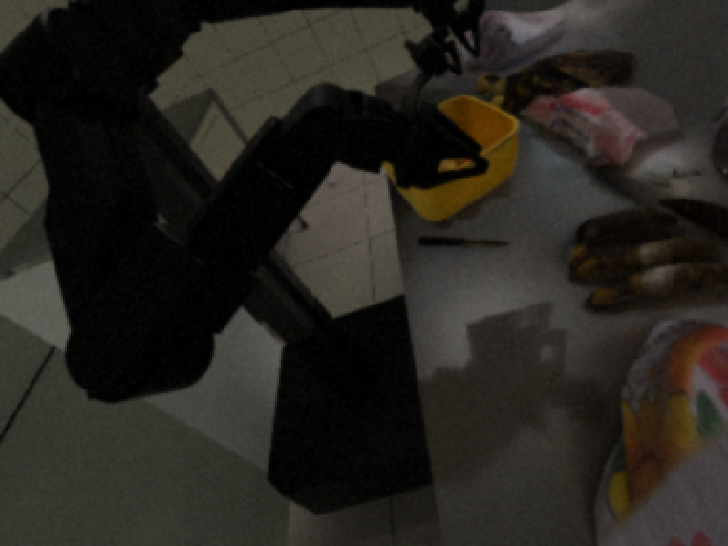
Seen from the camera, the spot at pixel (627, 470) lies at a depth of three hundred sixty-one millimetres.
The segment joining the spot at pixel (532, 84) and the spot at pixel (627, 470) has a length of six hundred ninety-six millimetres.
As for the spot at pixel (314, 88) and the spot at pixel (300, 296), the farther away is the spot at pixel (300, 296).
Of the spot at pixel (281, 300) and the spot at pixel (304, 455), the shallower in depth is the spot at pixel (281, 300).
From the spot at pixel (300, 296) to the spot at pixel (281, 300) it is one hundred twenty-seven millimetres.
